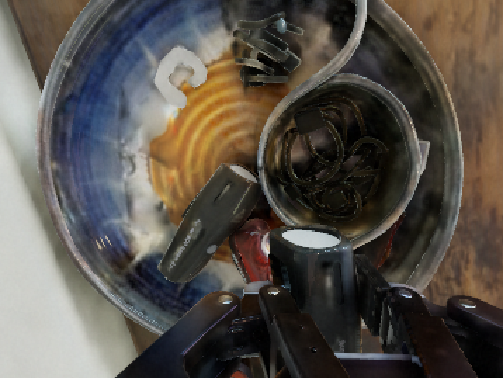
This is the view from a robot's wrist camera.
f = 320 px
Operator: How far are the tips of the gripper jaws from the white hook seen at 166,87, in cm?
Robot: ~16.2 cm
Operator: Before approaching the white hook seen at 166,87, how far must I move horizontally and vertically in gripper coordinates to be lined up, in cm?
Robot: 9.5 cm to the left, then 9.8 cm up
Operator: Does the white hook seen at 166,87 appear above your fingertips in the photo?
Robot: yes
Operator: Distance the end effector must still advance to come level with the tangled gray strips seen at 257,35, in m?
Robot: ~0.063 m
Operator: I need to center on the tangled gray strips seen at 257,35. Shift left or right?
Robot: left
